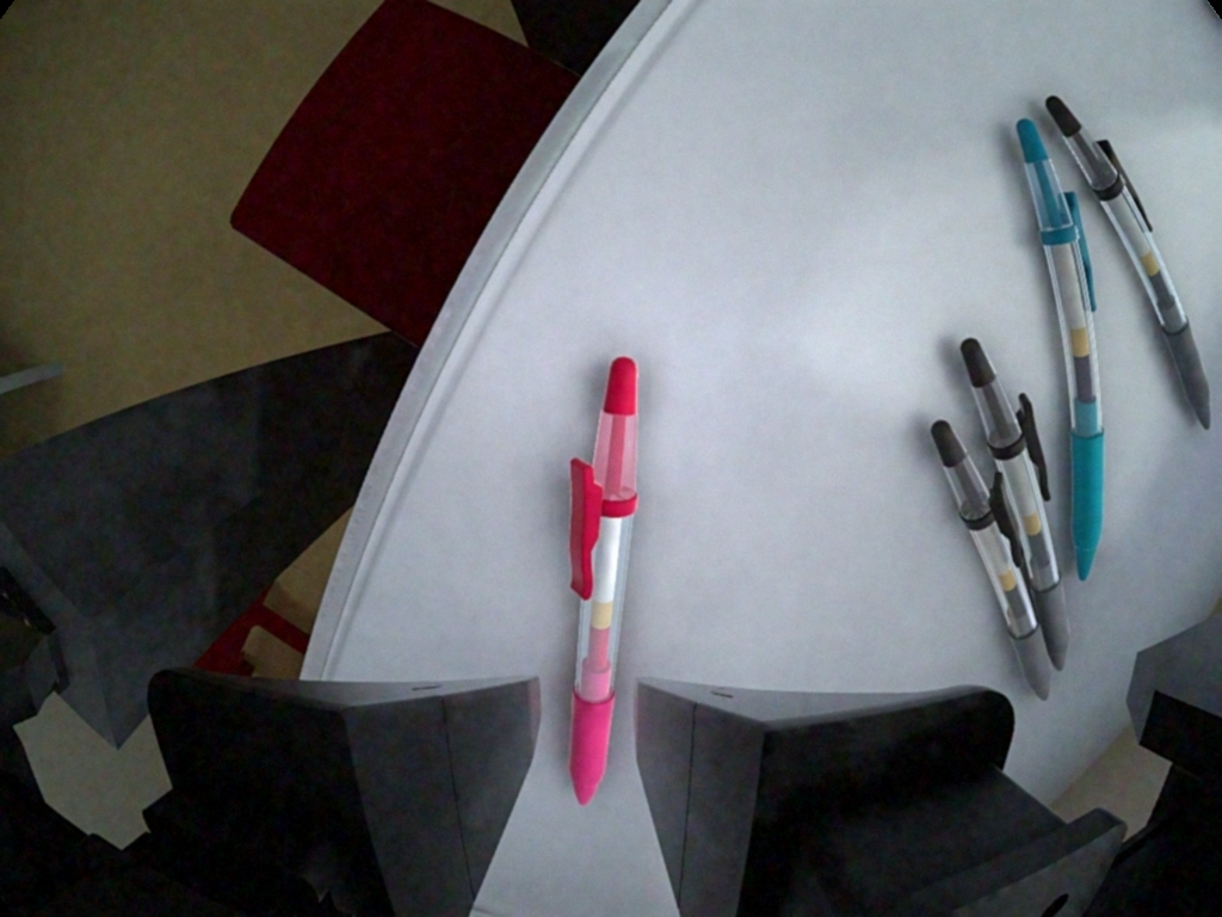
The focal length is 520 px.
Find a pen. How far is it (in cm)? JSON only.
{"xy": [599, 498], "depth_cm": 10.9}
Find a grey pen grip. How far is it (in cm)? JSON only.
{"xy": [1189, 379], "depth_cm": 9.8}
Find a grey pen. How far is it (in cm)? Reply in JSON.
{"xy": [1154, 278], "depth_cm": 8.9}
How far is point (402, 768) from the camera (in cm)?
4.5
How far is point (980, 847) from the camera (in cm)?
2.5
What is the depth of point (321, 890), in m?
0.030
